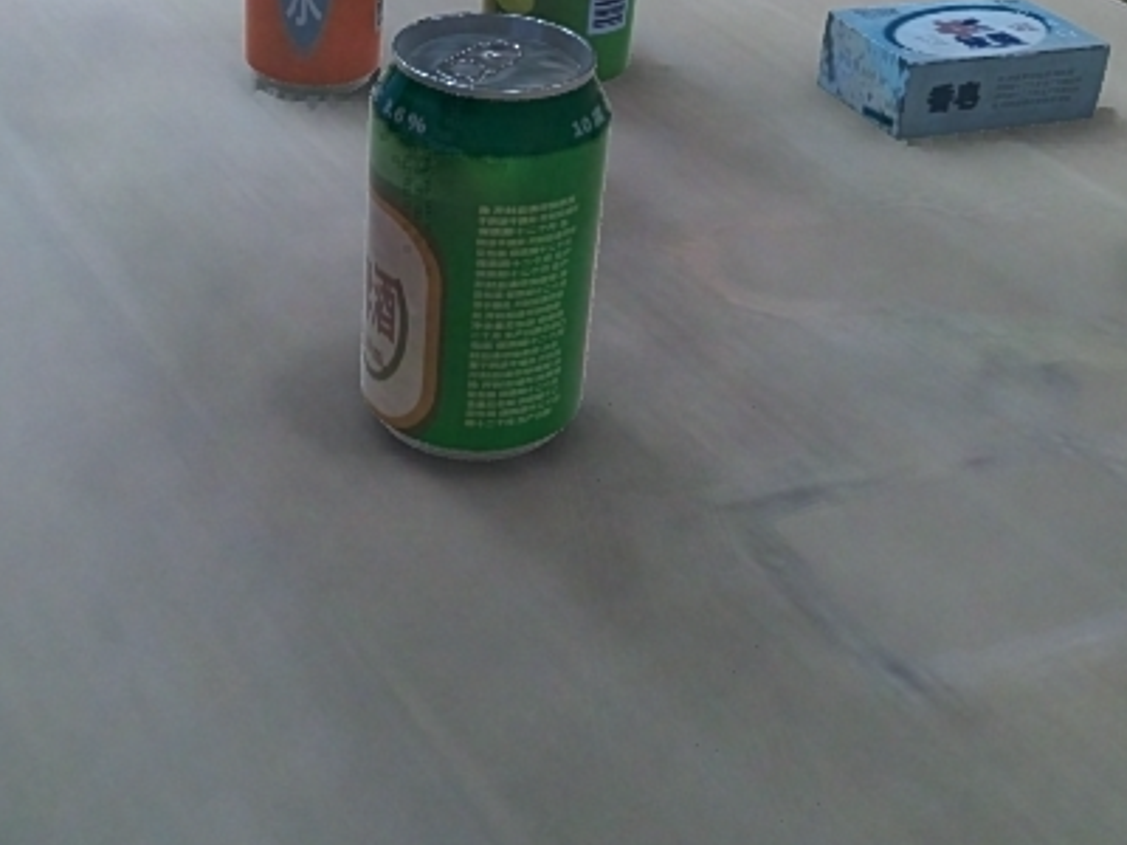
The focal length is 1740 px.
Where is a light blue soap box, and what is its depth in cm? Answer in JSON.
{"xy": [1032, 74], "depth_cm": 72.2}
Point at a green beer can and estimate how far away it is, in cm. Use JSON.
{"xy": [488, 297], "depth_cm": 46.5}
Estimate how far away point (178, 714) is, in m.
0.40
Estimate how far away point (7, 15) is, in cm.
76.1
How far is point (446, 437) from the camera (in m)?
0.49
